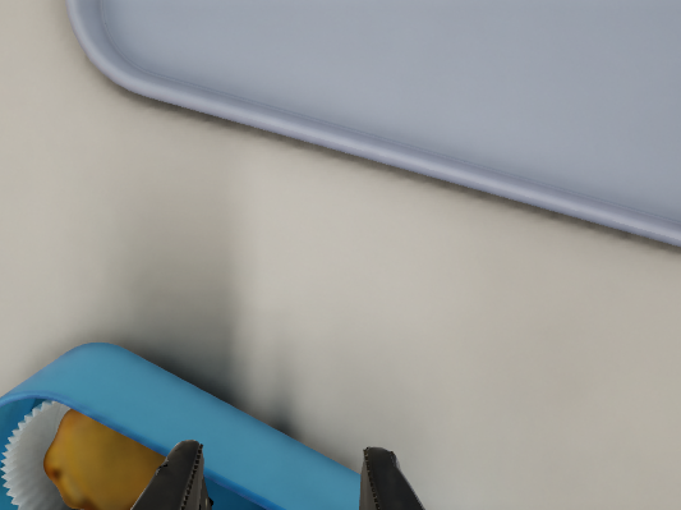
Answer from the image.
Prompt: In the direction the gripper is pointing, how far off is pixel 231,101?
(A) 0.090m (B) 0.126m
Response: B

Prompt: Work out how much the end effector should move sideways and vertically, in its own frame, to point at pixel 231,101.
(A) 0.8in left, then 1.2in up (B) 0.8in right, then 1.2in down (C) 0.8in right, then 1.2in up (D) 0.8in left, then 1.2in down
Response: A

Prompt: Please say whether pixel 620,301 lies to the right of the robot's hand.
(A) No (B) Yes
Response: B

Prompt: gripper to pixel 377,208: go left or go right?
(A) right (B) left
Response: A

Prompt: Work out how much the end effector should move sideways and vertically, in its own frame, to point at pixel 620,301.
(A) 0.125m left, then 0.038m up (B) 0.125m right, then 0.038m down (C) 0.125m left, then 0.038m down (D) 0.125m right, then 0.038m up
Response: B

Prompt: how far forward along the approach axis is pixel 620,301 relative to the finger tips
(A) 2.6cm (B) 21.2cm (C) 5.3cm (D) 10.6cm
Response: D

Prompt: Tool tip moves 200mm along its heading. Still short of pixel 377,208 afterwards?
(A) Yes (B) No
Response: B

